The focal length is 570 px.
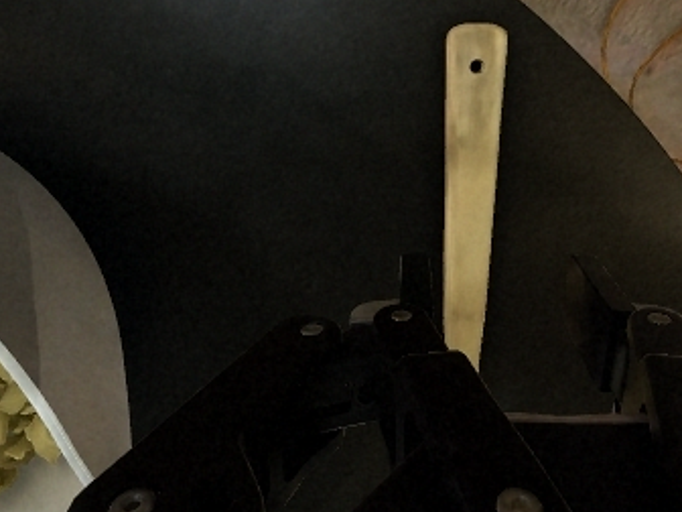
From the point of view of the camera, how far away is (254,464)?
0.332 feet

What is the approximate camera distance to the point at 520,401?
0.310 m

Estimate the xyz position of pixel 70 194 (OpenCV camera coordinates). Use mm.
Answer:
(-125, -29, 284)

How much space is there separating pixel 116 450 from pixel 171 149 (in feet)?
0.485

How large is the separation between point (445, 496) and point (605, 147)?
0.230 meters

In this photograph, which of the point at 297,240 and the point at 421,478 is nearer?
the point at 421,478

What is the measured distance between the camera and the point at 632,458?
0.080m

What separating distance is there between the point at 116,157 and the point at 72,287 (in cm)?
10.6

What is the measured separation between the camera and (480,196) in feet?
0.854

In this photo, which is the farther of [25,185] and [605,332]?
[25,185]

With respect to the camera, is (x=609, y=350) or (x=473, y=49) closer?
(x=609, y=350)

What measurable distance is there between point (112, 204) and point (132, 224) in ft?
0.042

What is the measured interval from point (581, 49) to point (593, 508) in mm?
1026

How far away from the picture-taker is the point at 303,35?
25.1cm

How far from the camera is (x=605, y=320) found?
0.125 meters

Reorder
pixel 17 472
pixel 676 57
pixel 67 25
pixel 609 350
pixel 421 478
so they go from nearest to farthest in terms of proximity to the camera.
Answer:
pixel 421 478, pixel 609 350, pixel 67 25, pixel 17 472, pixel 676 57

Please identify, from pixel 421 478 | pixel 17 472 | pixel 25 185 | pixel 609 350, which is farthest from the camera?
pixel 17 472

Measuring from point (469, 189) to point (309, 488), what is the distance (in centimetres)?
19.9

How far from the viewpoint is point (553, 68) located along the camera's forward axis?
0.813ft

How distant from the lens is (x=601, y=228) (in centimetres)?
27.3

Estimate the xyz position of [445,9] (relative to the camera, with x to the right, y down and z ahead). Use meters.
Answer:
(0.046, -0.108, 0.243)

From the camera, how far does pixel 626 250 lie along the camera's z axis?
0.276 metres

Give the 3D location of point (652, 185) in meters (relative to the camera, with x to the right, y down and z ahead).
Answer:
(0.153, -0.034, 0.263)
